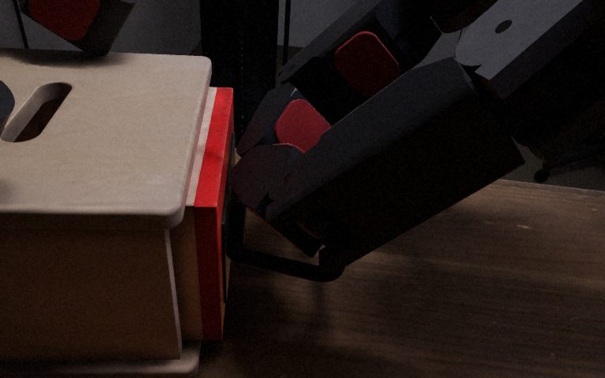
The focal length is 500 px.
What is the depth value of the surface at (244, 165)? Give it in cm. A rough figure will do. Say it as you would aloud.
Twenty-five centimetres.
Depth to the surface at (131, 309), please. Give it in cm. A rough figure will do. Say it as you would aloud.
Twenty-two centimetres.
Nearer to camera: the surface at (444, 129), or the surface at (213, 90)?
The surface at (444, 129).
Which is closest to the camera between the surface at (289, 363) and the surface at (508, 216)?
The surface at (289, 363).
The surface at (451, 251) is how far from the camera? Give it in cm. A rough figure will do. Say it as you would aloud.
Thirty-four centimetres.
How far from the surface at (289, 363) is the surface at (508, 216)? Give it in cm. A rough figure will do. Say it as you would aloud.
Twenty-one centimetres.
